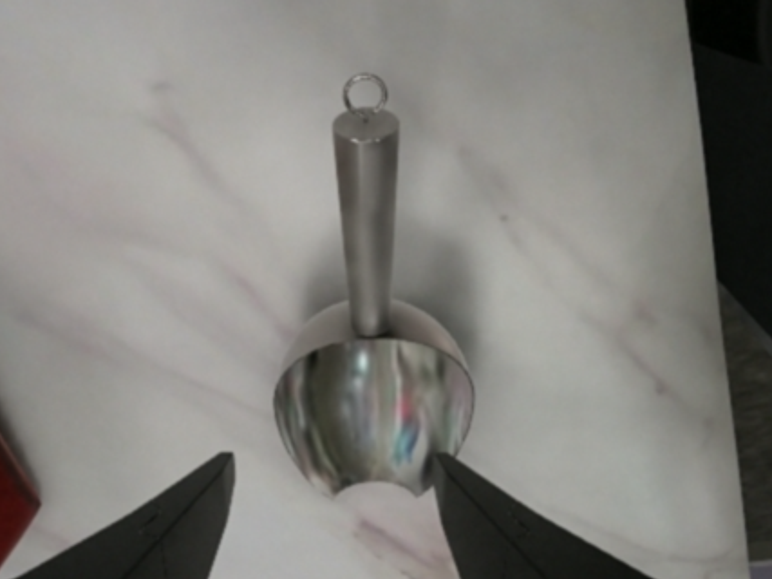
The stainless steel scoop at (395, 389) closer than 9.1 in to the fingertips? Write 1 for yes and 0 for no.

1

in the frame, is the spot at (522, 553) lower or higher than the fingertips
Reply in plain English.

The spot at (522, 553) is lower in the frame.

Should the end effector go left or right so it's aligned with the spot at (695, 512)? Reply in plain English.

Relative to the gripper, the spot at (695, 512) is on the right.

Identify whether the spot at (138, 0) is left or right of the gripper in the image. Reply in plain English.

With respect to the fingers, the spot at (138, 0) is located on the left.

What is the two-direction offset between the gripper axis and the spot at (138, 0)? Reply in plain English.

In gripper coordinates, pointing the fingers straight at the spot at (138, 0) calls for a shift of 8.1 cm left and 14.2 cm up.

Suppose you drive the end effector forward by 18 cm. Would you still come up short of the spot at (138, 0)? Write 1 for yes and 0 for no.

0

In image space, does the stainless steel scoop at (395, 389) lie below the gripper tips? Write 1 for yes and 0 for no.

0.

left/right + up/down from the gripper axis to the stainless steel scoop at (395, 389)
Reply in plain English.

To center the stainless steel scoop at (395, 389) on the tool axis, the gripper moves 3.6 cm right and 6.0 cm down.

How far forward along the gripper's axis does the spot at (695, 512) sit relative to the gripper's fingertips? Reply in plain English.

Projected onto the approach axis, the distance from the fingertips to the spot at (695, 512) comes to 13.8 cm.

